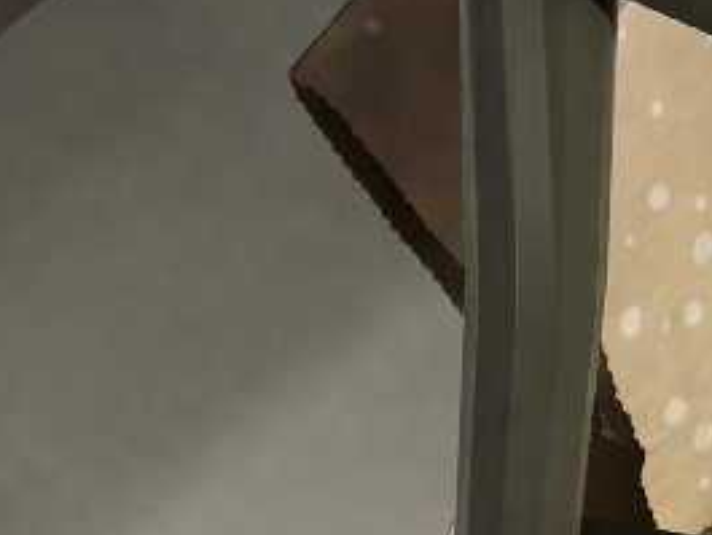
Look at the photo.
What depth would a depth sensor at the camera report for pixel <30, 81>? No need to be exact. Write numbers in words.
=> seventy-nine centimetres
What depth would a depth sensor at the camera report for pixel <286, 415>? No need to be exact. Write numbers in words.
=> seventy centimetres
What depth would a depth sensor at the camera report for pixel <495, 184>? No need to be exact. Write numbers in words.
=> seven centimetres
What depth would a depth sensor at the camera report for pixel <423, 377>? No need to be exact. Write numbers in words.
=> seventy centimetres
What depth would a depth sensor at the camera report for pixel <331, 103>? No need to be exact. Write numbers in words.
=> twenty-four centimetres
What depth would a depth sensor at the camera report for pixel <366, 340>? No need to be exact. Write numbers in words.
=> seventy-one centimetres
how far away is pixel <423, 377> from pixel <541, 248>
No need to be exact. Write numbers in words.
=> sixty-three centimetres
